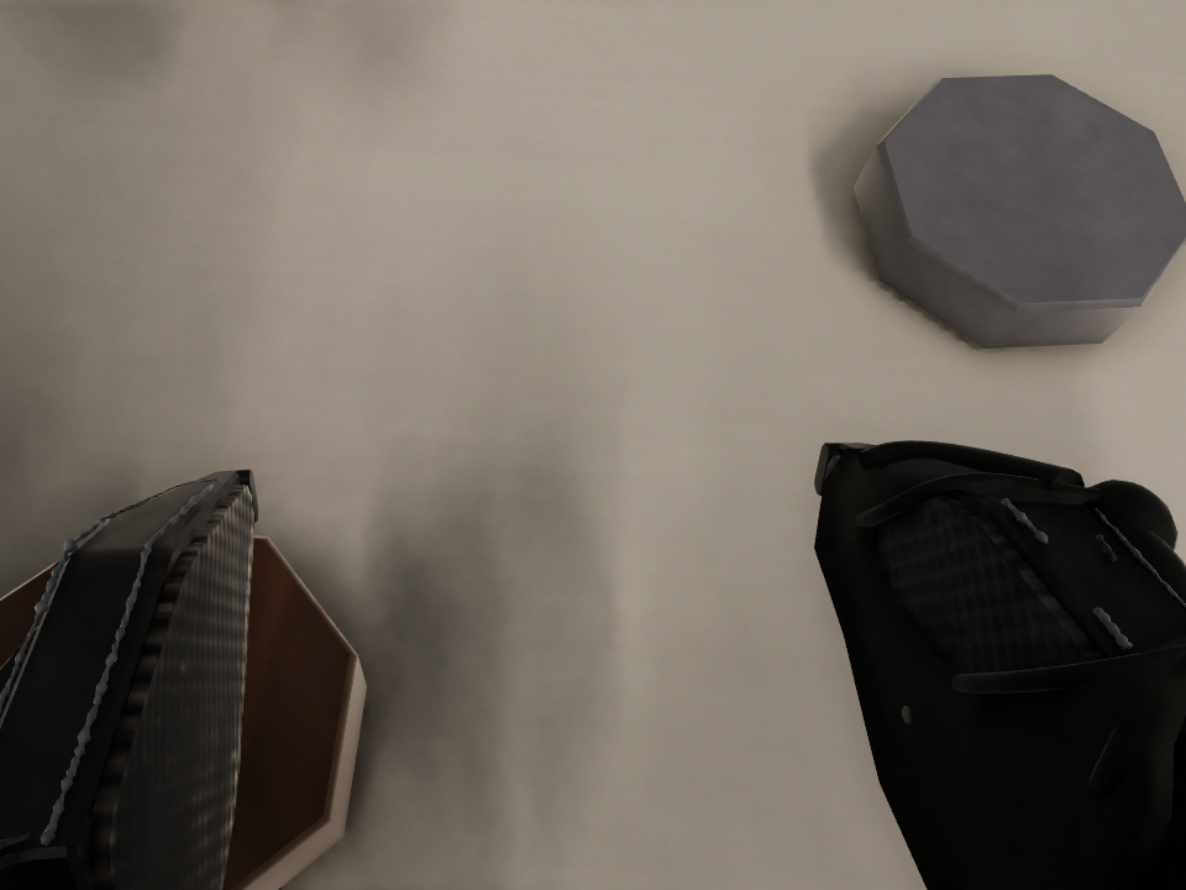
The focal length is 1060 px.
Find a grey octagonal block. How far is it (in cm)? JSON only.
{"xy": [1053, 235], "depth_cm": 15.5}
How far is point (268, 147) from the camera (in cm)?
17.6
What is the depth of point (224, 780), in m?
0.09
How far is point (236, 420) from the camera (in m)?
0.15
